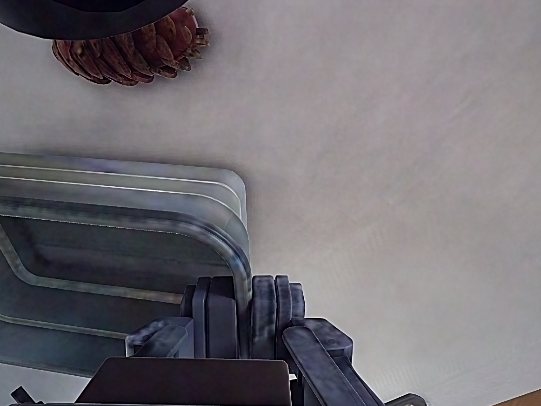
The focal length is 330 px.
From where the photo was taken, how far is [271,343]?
0.120m

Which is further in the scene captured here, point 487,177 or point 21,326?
point 21,326

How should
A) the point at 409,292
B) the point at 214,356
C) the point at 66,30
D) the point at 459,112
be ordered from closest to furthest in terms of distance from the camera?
1. the point at 66,30
2. the point at 214,356
3. the point at 459,112
4. the point at 409,292

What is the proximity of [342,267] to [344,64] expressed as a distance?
116mm

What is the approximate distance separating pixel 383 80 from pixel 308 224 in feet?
0.276

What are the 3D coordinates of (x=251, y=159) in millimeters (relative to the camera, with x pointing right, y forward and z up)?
(-10, 173, 23)

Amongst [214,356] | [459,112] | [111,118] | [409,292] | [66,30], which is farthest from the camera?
[409,292]

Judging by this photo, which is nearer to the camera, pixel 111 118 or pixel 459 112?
pixel 459 112

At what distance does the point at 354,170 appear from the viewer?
0.169 m

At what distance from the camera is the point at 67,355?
17.4 centimetres

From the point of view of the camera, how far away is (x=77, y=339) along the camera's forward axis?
182 mm

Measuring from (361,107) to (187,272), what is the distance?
0.451 feet

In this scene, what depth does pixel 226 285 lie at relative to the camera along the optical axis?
12.4 cm

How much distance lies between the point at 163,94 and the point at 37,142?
0.278ft

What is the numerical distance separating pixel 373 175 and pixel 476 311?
115 millimetres

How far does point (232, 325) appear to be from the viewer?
4.68 inches

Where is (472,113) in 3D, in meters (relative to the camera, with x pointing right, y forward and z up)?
(0.090, 0.148, 0.040)

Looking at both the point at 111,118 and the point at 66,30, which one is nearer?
the point at 66,30

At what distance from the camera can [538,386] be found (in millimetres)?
231

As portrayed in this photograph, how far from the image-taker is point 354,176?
6.72 inches

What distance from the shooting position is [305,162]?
0.170 m

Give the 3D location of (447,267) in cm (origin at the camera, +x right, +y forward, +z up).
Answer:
(10.2, 19.2, -3.7)

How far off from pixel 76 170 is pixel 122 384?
0.141 metres
